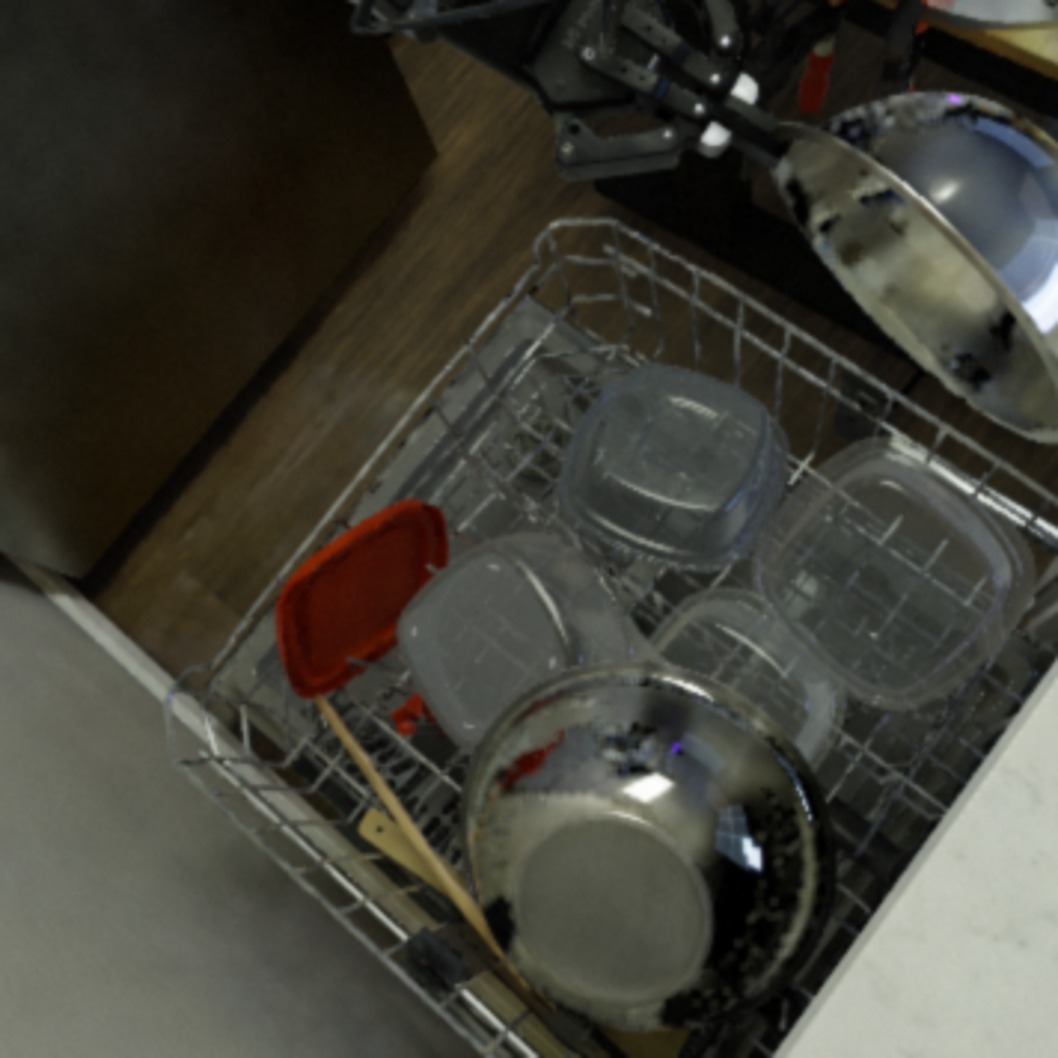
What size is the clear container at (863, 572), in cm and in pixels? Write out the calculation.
Physical span: about 18.1 cm
Edges: (802, 483), (983, 663)
Span in the image = sqrt((983 - 802)^2 + (663 - 483)^2) = 255 px
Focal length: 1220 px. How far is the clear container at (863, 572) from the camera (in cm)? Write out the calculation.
Depth = focal length * physical span / span in the image = 1220 * 18.1 / 255 = 86.6 cm
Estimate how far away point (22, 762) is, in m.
1.01
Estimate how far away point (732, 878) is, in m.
0.79
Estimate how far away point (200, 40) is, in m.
1.20
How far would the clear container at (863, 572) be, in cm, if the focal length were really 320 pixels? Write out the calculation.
Depth = focal length * physical span / span in the image = 320 * 18.1 / 255 = 22.7 cm
